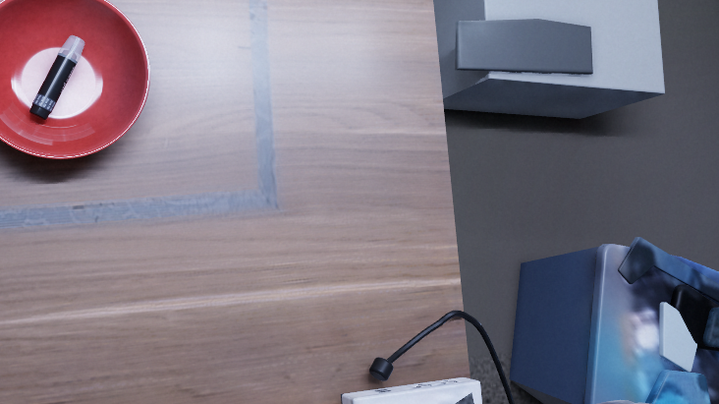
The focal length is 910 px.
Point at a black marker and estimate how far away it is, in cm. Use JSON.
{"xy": [41, 108], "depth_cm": 85.6}
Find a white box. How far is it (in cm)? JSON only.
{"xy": [502, 1], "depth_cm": 170.1}
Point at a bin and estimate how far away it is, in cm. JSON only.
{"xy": [584, 317], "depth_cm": 168.3}
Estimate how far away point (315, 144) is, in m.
0.970
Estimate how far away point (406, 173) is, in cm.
100.0
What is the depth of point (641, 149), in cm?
213.5
